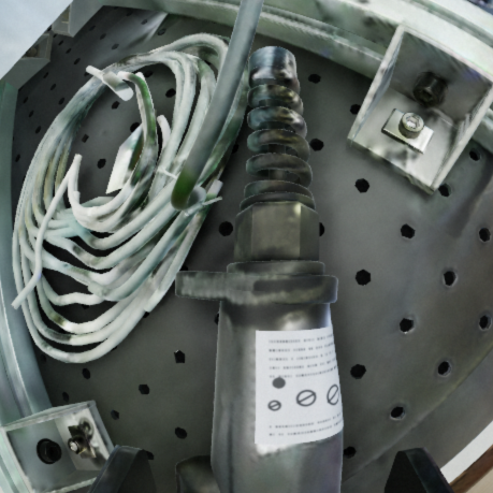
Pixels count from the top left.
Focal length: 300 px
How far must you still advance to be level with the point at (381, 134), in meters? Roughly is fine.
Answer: 0.05 m or so.
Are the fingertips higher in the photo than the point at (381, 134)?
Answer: No.
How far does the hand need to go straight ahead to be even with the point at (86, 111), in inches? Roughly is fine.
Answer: The point at (86, 111): 4 in.
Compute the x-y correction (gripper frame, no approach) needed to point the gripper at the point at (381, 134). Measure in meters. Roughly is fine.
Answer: The sideways and vertical offset from the gripper's axis to the point at (381, 134) is 0.04 m right and 0.10 m up.
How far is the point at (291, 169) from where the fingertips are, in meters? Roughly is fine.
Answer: Looks like 0.09 m.
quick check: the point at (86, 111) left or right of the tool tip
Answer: Left!
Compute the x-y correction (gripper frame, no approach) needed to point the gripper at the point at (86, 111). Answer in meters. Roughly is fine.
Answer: The sideways and vertical offset from the gripper's axis to the point at (86, 111) is 0.10 m left and 0.13 m up.
